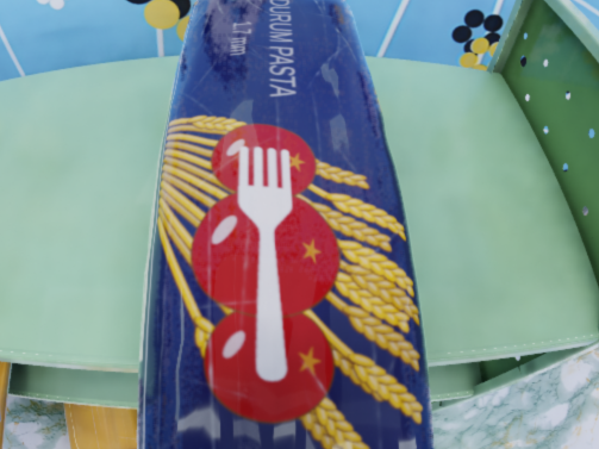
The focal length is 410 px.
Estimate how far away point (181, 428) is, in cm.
7.8
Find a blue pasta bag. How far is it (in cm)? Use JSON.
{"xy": [263, 291], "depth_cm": 8.9}
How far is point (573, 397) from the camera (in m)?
0.401
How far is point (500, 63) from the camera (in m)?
0.240
